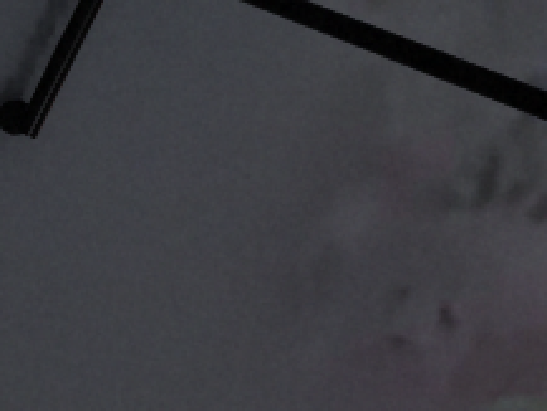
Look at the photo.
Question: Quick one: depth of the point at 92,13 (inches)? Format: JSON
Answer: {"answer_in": 65.5}

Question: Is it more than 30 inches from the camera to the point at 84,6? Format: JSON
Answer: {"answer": true}

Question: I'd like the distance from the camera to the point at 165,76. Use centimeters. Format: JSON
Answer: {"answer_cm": 183.0}

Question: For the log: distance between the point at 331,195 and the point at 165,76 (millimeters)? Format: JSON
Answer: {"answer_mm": 332}

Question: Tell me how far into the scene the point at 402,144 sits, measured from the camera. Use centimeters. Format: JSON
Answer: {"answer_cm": 214.3}

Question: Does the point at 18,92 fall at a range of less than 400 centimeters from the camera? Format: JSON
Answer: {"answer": true}

